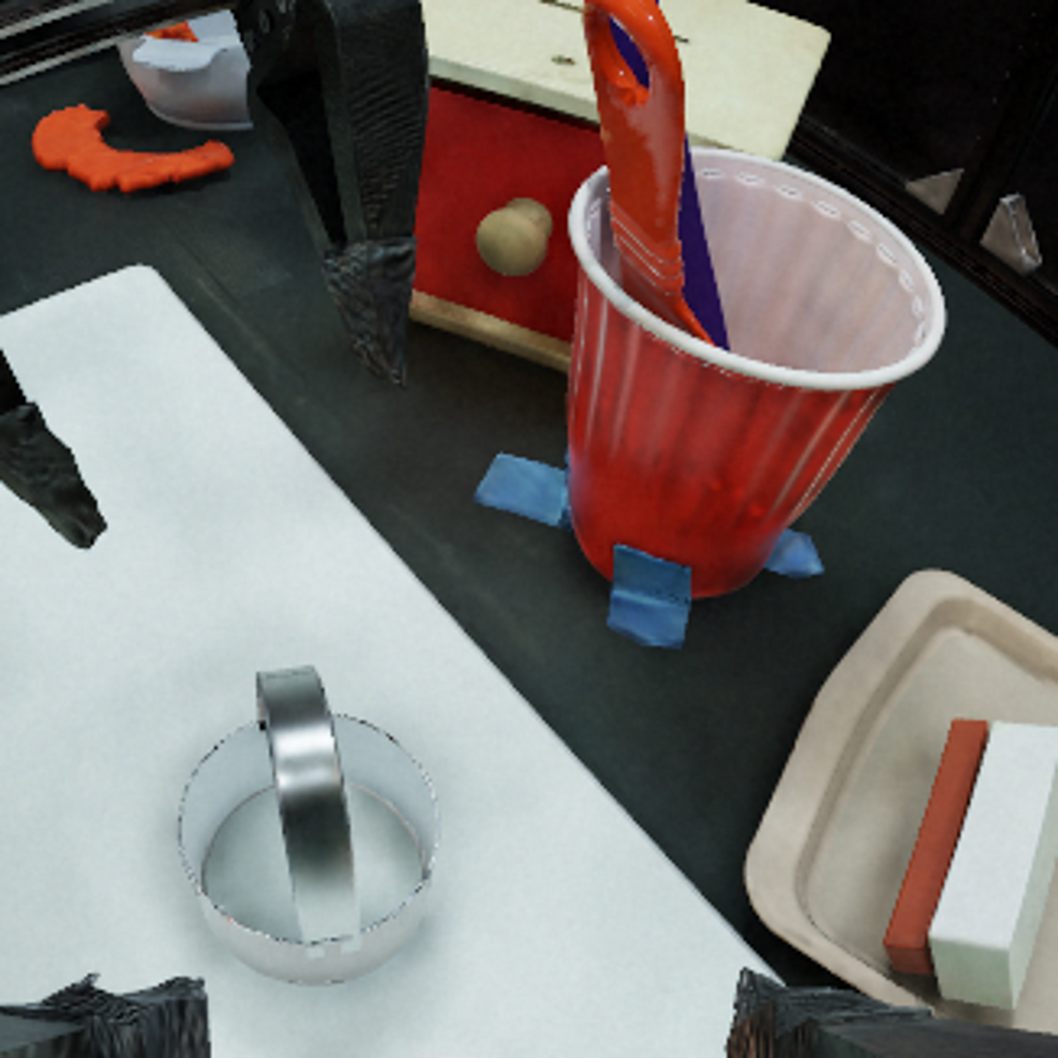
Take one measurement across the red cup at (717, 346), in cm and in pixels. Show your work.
True size ≈ 13.4 cm
Endpoints: (600, 574), (807, 172)
Size in pixels = √((807 - 600)² + (574 - 172)²) = 452 px
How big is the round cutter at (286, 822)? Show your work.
True size ≈ 6.1 cm
Endpoints: (208, 753), (412, 934)
Size in pixels = √((412 - 208)² + (934 - 753)²) = 273 px
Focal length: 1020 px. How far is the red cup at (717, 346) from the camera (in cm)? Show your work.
Depth = focal length × true size / size in pixels = 1020 × 13.4 / 452 = 30.2 cm
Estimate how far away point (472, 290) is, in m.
0.363
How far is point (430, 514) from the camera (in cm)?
31.9
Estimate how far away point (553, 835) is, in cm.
25.4
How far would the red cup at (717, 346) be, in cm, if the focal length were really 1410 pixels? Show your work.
Depth = focal length × true size / size in pixels = 1410 × 13.4 / 452 = 41.8 cm
